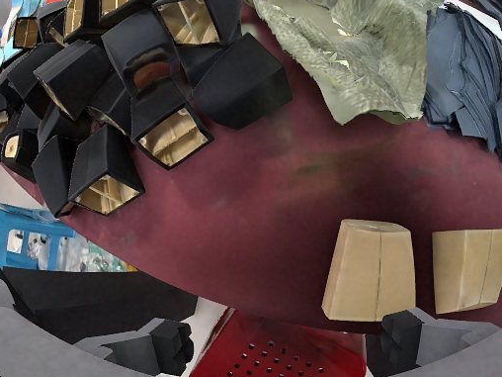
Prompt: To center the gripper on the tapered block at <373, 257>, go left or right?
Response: right

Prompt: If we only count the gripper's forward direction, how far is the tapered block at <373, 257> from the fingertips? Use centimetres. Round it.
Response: 6

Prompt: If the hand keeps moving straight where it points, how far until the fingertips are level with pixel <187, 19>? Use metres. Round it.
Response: 0.05

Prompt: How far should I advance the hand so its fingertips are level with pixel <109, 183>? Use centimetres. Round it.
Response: 10

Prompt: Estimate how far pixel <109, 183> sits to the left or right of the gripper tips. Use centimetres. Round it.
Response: left: 17

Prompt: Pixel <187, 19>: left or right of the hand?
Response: left

